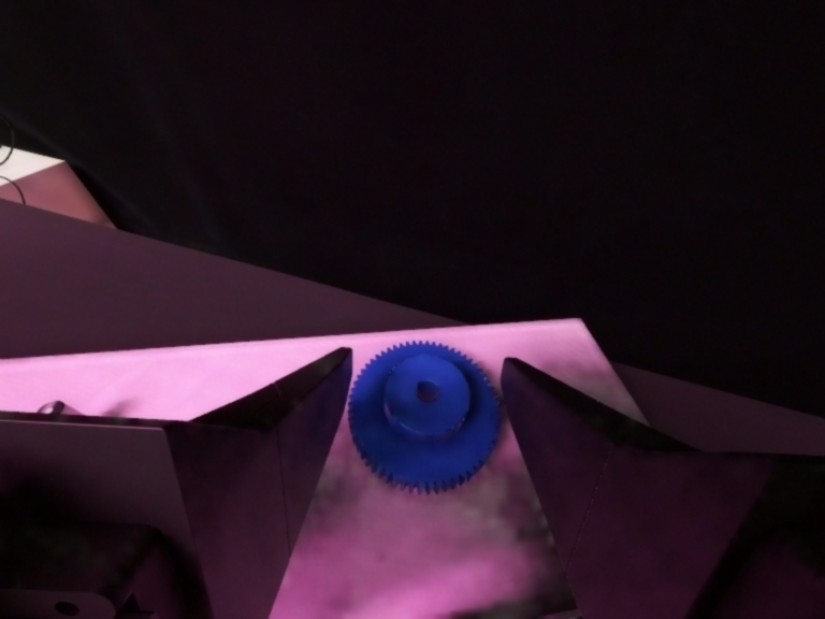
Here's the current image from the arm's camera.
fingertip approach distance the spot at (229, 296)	7.5 centimetres.
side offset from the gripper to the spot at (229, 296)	11.2 centimetres to the left.
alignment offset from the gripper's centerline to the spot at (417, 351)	0.3 centimetres to the left, 1.0 centimetres down.
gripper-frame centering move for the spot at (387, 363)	1.7 centimetres to the left, 1.3 centimetres down.
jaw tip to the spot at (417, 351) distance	3.3 centimetres.
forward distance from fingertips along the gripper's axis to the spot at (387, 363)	2.4 centimetres.
